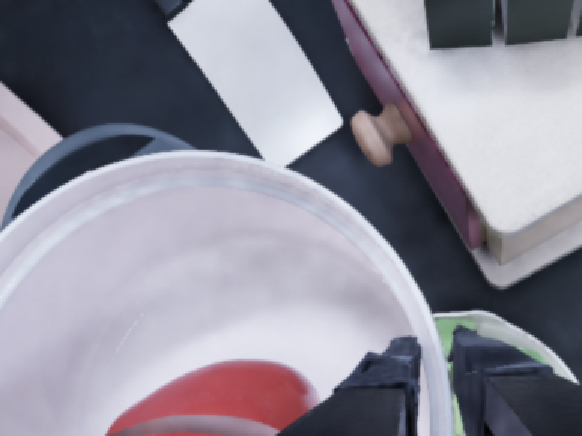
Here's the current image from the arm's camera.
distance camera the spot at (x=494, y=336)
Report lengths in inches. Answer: 11.4
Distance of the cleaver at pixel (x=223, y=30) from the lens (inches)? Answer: 14.8
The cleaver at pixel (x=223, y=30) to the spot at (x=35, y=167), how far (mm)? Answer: 212
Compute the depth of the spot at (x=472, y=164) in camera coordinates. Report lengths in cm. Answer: 21.7
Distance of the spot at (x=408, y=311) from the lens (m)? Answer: 0.145
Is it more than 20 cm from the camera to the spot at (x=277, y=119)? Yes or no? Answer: Yes.
